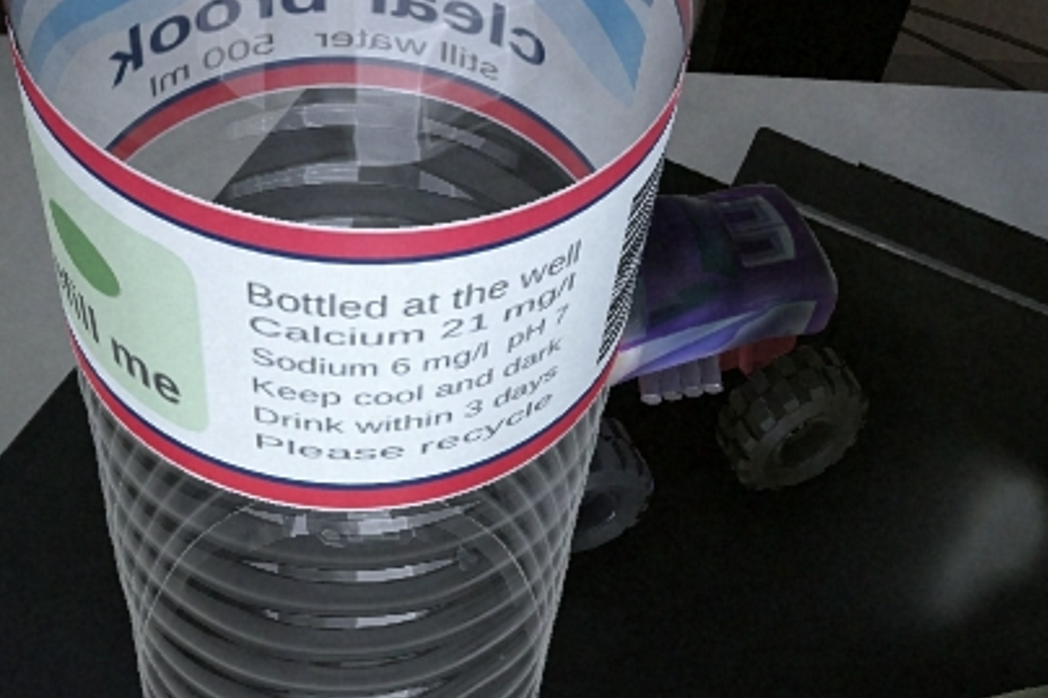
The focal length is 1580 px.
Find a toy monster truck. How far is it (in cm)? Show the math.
Pixel: (766, 276)
Endpoints: (686, 194), (764, 487)
Apparent span = √((764 - 686)² + (487 - 194)²) = 303 px
Physical span ≈ 5.5 cm
Depth = focal length × physical span / apparent span = 1580 × 5.5 / 303 = 28.7 cm
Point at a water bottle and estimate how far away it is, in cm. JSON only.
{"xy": [333, 496], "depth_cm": 15.9}
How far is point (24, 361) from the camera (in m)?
0.523
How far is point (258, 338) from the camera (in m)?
0.140
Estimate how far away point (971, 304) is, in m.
0.329
